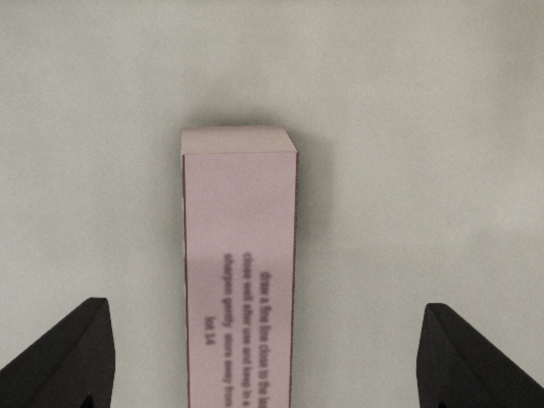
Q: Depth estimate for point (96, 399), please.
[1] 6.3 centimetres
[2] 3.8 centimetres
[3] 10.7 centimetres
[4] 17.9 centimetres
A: 3
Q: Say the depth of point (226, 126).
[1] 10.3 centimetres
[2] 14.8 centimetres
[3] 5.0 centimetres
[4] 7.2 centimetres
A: 2
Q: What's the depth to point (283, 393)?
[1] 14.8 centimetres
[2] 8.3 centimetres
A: 1
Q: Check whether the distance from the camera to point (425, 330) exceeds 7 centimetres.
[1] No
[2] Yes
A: 2
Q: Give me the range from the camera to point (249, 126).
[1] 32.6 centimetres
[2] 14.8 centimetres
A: 2
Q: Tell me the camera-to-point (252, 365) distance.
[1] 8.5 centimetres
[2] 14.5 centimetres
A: 2
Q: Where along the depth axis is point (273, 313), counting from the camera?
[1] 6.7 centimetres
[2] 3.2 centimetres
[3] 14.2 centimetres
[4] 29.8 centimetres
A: 3
